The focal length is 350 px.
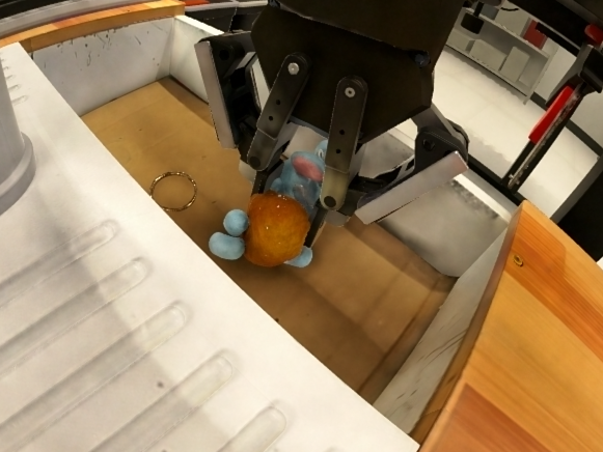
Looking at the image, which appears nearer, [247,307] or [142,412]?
[142,412]

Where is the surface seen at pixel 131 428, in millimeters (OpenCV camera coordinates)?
(-39, 47, 64)

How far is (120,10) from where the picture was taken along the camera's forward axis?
23.3 cm

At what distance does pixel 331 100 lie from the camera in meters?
0.140

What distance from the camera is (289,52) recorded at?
0.441 ft

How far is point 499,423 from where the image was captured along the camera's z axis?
8.4cm

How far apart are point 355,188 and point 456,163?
53 millimetres

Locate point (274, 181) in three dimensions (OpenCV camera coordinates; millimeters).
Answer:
(-15, -25, 195)

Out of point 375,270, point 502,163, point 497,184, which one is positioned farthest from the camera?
point 502,163

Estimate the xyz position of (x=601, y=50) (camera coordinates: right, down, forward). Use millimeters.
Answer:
(247, -144, 184)

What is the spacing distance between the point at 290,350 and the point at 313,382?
0.034ft

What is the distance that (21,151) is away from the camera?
0.093m

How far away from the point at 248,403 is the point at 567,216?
44.7 cm

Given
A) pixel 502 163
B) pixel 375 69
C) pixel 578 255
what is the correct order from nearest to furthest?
1. pixel 375 69
2. pixel 578 255
3. pixel 502 163

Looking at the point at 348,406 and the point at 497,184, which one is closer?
the point at 348,406

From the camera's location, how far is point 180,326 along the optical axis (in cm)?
8.4

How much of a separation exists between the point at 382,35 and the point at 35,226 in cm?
12.6

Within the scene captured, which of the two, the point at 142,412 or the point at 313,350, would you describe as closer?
the point at 142,412

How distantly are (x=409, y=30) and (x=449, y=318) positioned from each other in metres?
0.133

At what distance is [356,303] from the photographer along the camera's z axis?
209 mm

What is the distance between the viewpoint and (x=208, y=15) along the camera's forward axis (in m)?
1.087

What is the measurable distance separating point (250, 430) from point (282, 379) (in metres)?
0.015

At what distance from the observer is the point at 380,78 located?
12.4 cm
